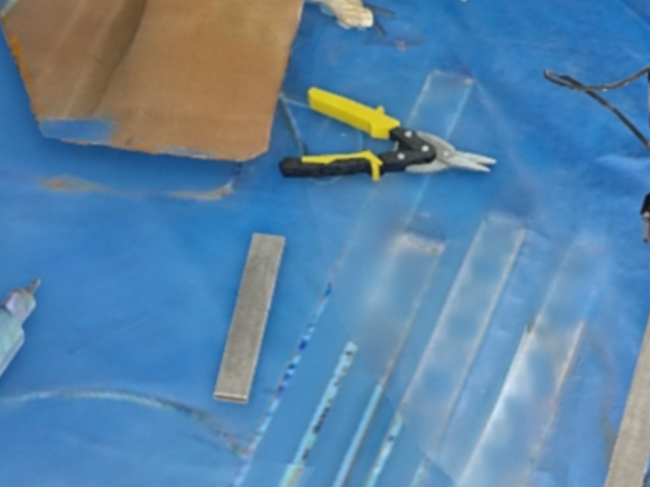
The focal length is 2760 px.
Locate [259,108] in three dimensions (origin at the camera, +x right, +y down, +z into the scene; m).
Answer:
(-0.079, -0.162, 3.311)

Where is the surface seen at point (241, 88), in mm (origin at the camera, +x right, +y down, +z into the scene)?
(-102, -188, 3331)

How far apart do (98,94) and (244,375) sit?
428mm

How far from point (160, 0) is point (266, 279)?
425 mm

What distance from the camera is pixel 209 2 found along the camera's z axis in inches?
134.04

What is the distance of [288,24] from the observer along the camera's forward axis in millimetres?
3407

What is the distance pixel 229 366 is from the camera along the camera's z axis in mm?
3121

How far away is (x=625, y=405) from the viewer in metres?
3.024

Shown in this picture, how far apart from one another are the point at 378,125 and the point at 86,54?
0.369 meters

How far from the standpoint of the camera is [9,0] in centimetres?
343.8

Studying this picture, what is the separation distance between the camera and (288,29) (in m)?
3.402

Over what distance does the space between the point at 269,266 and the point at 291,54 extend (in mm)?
312

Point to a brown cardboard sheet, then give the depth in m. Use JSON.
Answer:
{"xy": [155, 37], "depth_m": 3.374}

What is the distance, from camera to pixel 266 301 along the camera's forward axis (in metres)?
3.178

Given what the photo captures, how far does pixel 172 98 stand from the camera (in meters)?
3.312
